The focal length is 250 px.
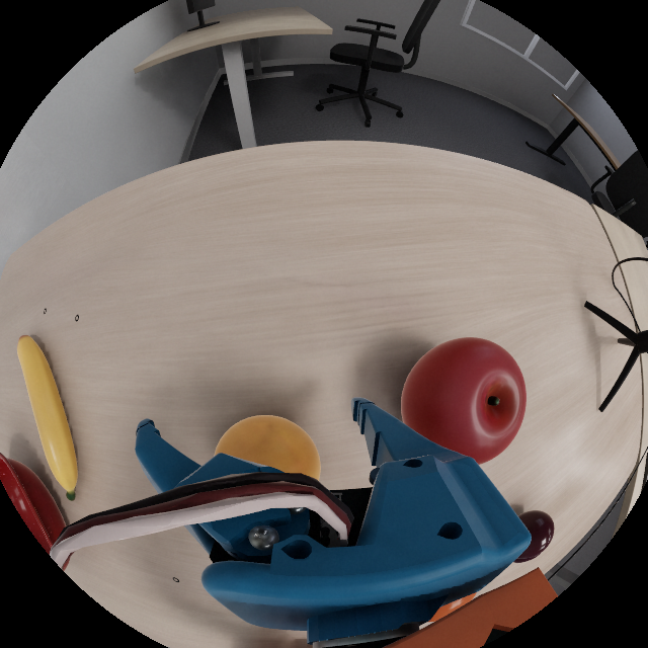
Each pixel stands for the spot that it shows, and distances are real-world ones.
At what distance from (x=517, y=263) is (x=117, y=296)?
1.272 ft

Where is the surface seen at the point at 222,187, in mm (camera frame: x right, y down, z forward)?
(-95, -127, 194)

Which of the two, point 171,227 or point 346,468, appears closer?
point 346,468

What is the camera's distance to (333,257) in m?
0.183

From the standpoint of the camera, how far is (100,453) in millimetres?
132

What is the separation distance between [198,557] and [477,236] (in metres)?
0.384

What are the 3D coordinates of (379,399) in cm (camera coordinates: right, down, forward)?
(3.8, 5.1, 16.1)

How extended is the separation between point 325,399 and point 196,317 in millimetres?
109

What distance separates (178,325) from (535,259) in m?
0.359

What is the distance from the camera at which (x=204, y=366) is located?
0.158 m

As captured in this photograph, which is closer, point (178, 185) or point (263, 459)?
point (263, 459)

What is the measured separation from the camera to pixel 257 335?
166 millimetres

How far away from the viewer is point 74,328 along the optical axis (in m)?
0.154

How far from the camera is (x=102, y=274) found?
16.8 centimetres

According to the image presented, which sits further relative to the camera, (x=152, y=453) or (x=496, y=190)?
(x=496, y=190)

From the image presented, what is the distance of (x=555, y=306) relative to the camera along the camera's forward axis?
192 mm

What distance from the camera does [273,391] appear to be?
0.158 meters
